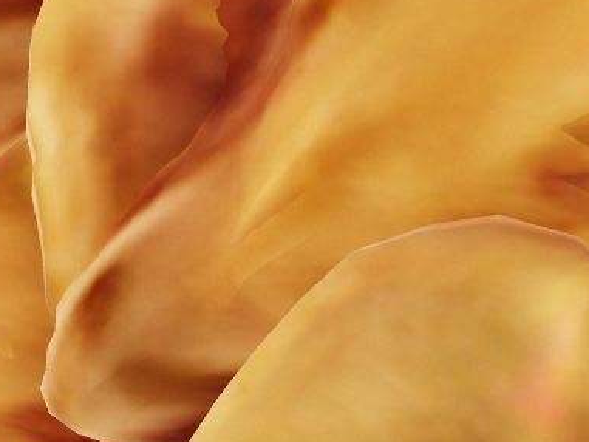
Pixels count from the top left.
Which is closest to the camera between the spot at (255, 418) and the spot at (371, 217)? the spot at (255, 418)
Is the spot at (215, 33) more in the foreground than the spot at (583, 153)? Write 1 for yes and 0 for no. 0
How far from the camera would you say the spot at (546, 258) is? 69 mm
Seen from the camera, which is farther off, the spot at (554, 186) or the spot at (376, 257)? the spot at (554, 186)
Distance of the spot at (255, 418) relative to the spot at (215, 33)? 52 mm
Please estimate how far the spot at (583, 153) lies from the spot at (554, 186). 3 mm
